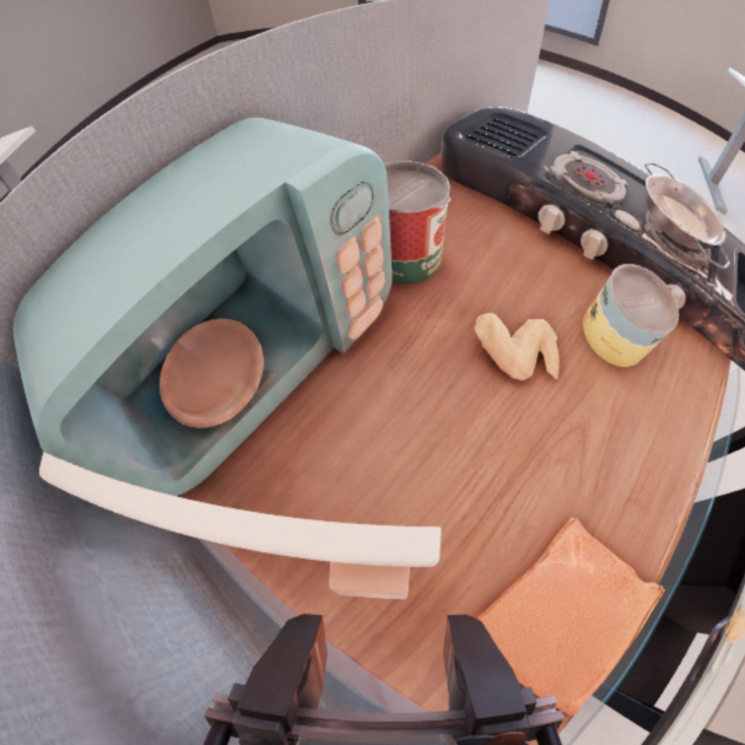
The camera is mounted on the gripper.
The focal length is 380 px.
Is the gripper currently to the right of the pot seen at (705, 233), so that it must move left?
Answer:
no
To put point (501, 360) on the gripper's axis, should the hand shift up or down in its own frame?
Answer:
up
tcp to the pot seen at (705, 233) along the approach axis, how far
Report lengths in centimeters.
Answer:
19.1 centimeters
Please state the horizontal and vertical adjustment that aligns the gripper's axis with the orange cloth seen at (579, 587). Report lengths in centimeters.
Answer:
12.6 centimeters to the right; 5.6 centimeters down
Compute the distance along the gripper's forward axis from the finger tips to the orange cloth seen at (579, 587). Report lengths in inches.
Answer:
3.2 inches
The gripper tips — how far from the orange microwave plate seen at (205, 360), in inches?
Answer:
8.4 inches
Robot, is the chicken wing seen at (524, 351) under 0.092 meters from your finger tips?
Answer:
no
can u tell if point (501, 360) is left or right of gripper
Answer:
right
